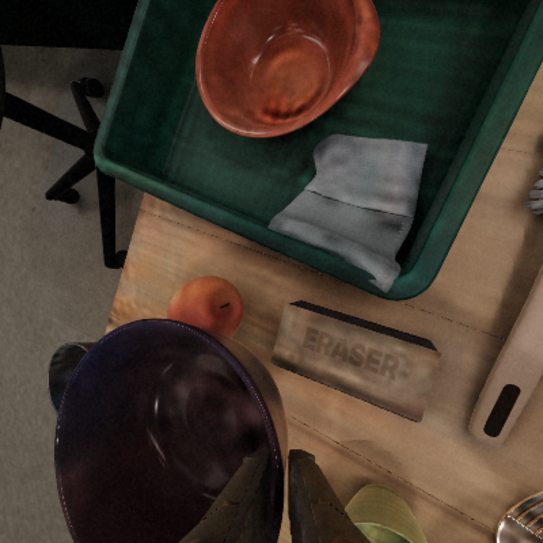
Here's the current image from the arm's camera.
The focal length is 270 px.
pre-approach TCP alignment for the grey cloth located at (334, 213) ... right by 4.5 centimeters, then up by 15.3 centimeters
fingertip offset to the eraser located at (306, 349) ... right by 1.9 centimeters, then up by 3.4 centimeters, then forward by 9.5 centimeters
forward distance from the jaw tips along the tool axis to the metal utensil ... 7.9 centimeters
